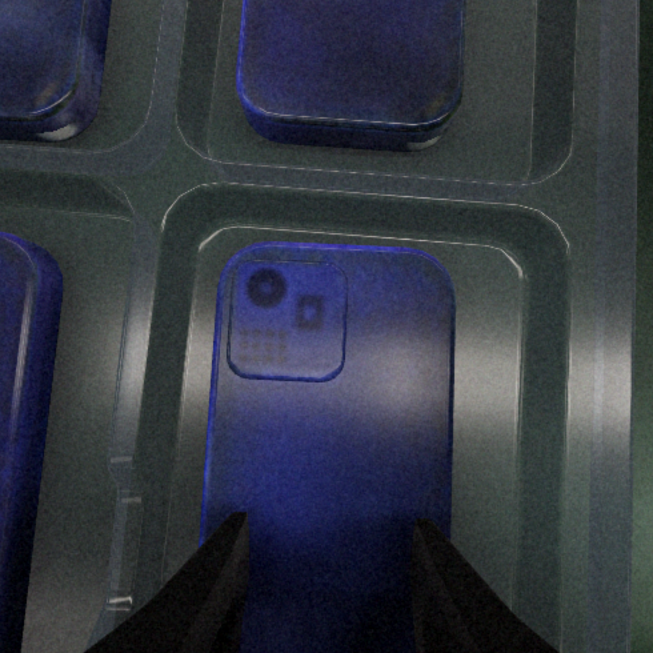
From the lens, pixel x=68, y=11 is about 12 centimeters away.
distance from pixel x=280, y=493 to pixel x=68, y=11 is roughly 12 centimeters
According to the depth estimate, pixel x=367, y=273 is 11 centimeters from the camera.
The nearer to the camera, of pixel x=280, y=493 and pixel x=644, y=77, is pixel x=280, y=493.
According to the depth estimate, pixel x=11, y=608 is 11 centimeters from the camera.
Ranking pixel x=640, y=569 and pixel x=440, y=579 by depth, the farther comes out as pixel x=640, y=569.
